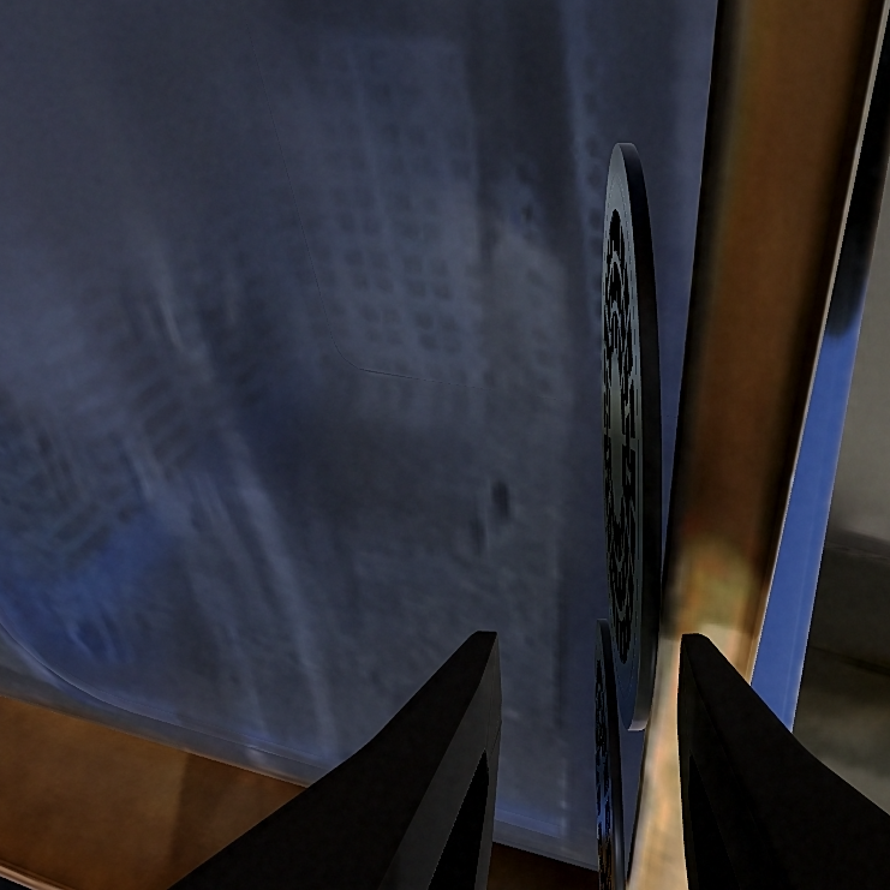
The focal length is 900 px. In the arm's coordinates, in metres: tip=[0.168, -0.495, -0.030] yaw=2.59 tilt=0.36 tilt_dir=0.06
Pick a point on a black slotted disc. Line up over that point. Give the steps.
Black slotted disc: pixel (623, 338)
Spot straight below the gripper: (631, 561)
Offset right in the image ≈ -0.010 m
Offset up in the image ≈ 0.020 m
Image right, in the arm's axes = (cos(yaw), sin(yaw)) = (cos(2.59), sin(2.59)) = (-0.852, 0.524)
Image up, in the arm's axes = (-sin(yaw), cos(yaw)) = (-0.524, -0.852)
Move = offset right × image right + offset up × image up = -0.010 × (-0.852, 0.524) + 0.020 × (-0.524, -0.852) = (-0.002, -0.022) m
New position = tip + move = (0.168, -0.495) + (-0.002, -0.022) = (0.166, -0.517) m
Length of the move = √((-0.002)² + (-0.022)²) = 0.022 m
Lined up before moving (within 0.02 m)? 0.022 ≥ 0.02, so no
